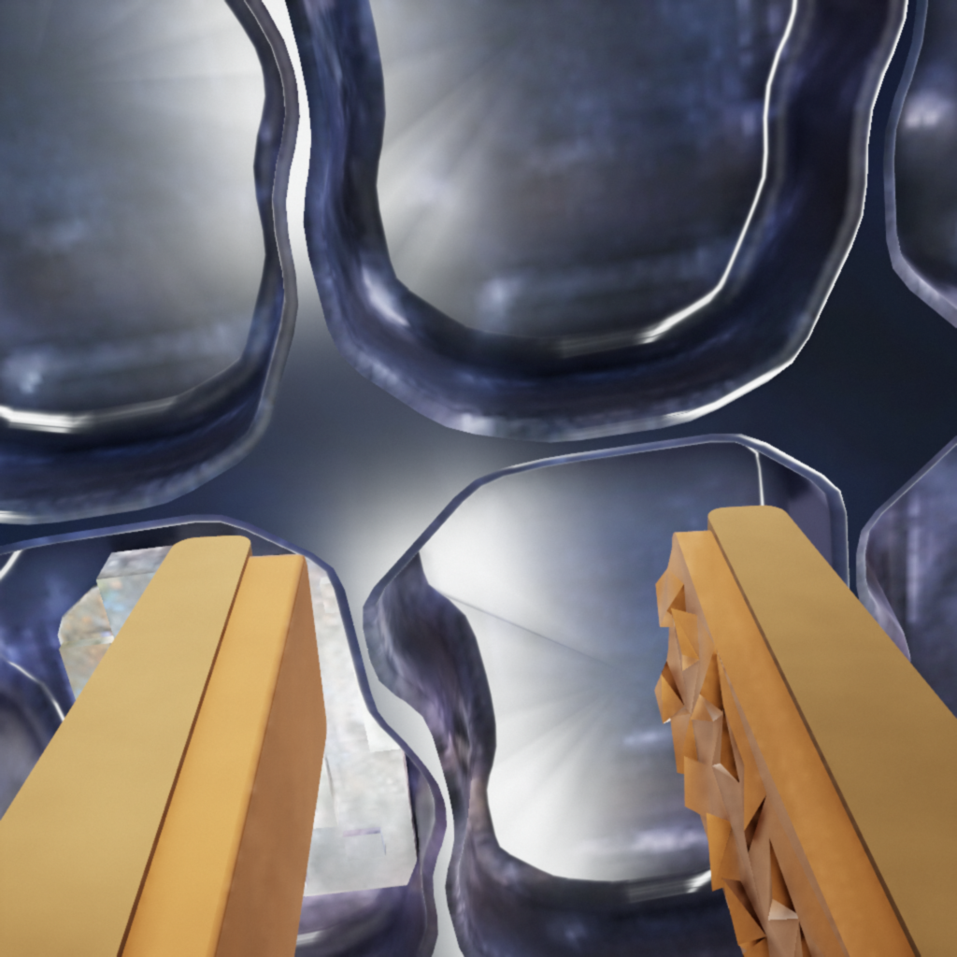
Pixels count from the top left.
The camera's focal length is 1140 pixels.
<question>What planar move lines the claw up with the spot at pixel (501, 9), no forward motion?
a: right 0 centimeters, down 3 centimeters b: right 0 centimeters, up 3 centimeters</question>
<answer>b</answer>
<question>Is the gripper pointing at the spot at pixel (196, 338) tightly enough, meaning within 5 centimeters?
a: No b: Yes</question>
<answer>b</answer>
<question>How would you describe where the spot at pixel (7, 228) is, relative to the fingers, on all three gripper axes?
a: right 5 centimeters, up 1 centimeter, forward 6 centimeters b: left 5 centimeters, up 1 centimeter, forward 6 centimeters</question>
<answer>b</answer>
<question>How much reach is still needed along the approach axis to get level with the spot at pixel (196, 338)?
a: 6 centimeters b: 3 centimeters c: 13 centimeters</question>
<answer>a</answer>
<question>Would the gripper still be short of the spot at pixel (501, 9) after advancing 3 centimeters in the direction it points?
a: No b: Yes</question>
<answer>b</answer>
